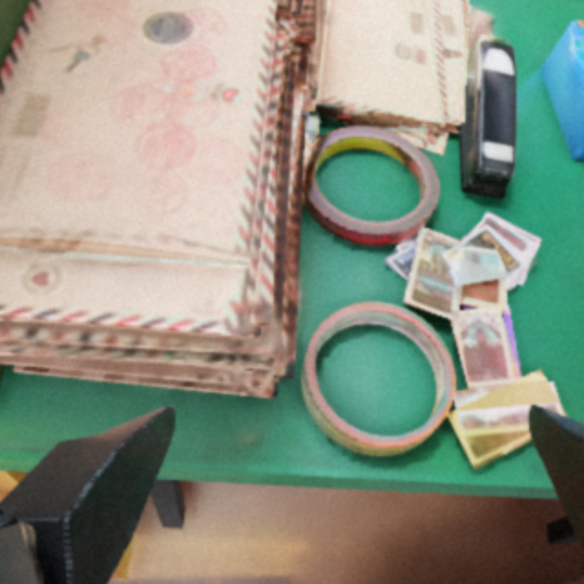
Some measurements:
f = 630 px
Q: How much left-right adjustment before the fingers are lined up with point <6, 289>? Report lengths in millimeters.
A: Approximately 130 millimeters left.
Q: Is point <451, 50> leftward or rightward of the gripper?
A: Right.
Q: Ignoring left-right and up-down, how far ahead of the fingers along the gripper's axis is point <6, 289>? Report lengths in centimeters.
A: Looks like 8.0 centimeters.
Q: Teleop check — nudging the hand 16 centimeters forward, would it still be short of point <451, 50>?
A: yes
